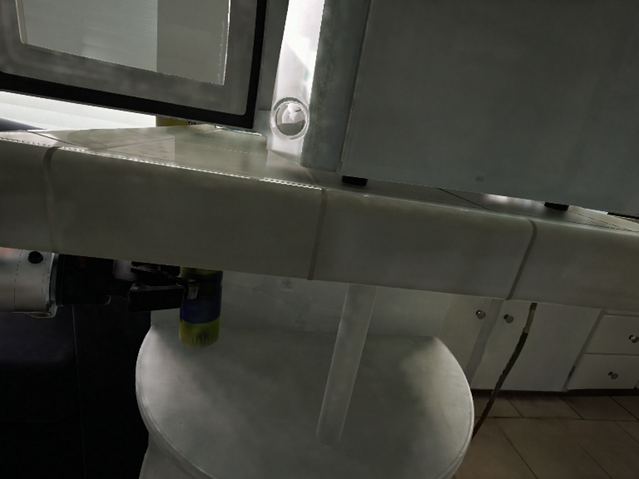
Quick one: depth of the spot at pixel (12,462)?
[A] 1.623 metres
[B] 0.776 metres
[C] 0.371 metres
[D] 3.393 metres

[B]

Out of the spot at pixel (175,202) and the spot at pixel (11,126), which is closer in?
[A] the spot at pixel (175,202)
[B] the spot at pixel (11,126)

[A]

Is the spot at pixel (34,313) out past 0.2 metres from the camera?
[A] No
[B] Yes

[B]

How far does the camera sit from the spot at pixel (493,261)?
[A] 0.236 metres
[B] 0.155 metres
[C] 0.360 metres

[A]

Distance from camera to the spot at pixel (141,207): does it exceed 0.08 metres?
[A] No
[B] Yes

[B]

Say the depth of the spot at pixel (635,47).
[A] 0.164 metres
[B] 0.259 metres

[B]

